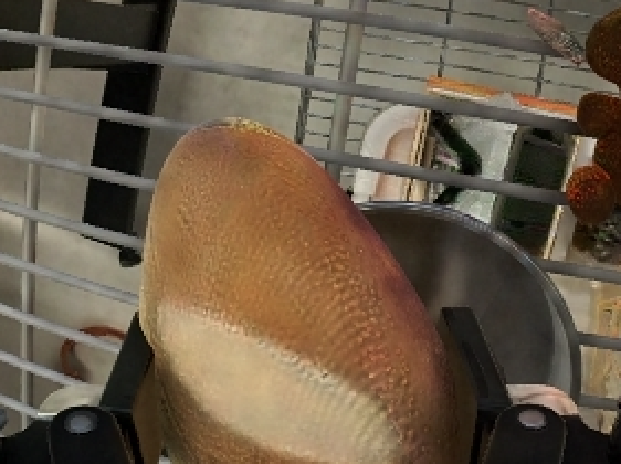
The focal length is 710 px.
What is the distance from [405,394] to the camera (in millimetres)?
121

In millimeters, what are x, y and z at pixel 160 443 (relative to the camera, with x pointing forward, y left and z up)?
(134, 29, -42)

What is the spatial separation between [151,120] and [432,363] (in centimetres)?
12.4

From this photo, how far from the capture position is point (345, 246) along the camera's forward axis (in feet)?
0.416

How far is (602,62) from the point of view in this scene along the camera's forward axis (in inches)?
6.34

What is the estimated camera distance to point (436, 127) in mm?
558

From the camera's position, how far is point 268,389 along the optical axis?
118mm

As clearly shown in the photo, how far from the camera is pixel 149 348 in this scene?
13.2 centimetres

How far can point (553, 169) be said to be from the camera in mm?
541

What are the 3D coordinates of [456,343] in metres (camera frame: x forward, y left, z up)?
(0.134, -0.028, -0.022)

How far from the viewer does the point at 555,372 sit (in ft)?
0.621

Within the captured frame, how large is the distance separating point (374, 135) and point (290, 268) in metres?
0.501

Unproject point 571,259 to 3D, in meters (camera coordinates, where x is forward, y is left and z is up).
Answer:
(0.606, -0.233, -0.029)

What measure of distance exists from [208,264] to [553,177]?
47.0cm

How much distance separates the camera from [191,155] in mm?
135
